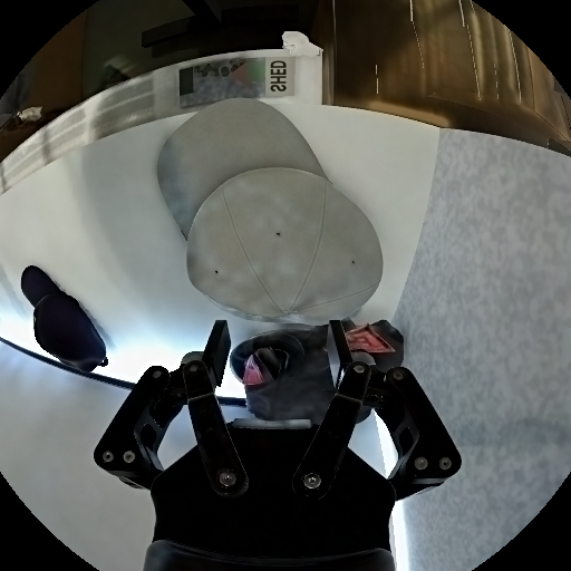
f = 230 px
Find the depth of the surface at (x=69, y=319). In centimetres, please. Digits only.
28.8
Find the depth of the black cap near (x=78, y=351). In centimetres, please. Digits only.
29.7
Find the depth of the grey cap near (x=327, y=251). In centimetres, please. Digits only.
16.4
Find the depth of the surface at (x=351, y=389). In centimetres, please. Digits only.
8.9
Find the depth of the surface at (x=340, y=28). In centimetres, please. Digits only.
17.1
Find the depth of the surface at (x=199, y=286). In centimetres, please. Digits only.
19.3
